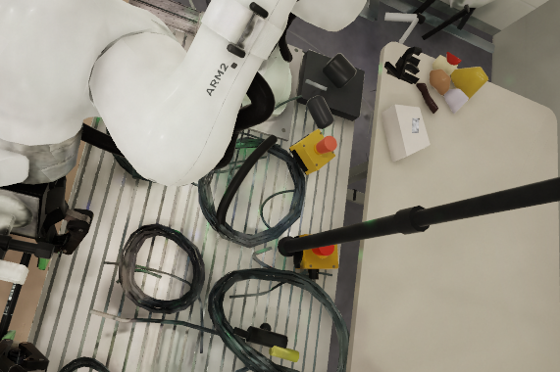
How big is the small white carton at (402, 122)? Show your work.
Actual span: about 11.7 cm
Endpoints: (397, 104), (411, 154)
Span in the image = sqrt((411 - 397)^2 + (154 - 104)^2) = 52 px
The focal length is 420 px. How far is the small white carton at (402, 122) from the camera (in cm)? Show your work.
Depth = focal length * actual span / span in the image = 420 * 11.7 / 52 = 94.5 cm
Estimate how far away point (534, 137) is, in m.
1.175
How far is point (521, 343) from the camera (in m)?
1.019
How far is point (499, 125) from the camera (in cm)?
113.3
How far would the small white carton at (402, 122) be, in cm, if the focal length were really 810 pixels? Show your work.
Depth = focal length * actual span / span in the image = 810 * 11.7 / 52 = 182.2 cm
